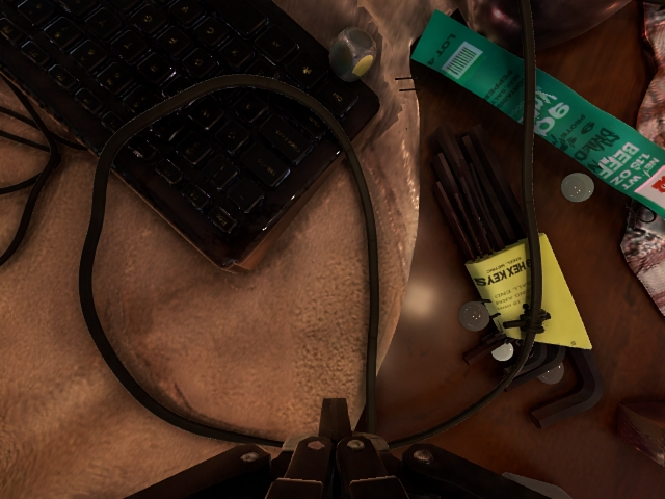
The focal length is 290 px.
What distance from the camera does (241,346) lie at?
0.563 feet

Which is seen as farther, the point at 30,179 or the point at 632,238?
the point at 632,238

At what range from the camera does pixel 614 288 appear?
193 millimetres

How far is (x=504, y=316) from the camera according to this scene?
16.9 cm

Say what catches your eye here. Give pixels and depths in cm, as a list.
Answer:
- black usb cable (28, 208): 16.4 cm
- colour die (355, 47): 15.6 cm
- translucent disc (575, 181): 18.9 cm

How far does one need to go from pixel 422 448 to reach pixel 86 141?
0.209 meters

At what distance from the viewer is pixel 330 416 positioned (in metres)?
0.111

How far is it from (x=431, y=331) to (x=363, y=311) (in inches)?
1.89

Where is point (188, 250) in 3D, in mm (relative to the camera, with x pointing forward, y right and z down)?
(172, -85, 0)

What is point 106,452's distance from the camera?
160 millimetres

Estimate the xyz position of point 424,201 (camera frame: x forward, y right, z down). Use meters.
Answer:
(0.190, 0.060, -0.032)

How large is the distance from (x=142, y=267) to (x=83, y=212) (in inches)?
2.05

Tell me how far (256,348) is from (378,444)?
0.318 ft

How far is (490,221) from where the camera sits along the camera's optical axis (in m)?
0.172

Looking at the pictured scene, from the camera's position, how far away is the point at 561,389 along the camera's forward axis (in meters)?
0.187

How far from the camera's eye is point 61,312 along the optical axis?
16.7cm

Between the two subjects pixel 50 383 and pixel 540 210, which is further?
pixel 540 210
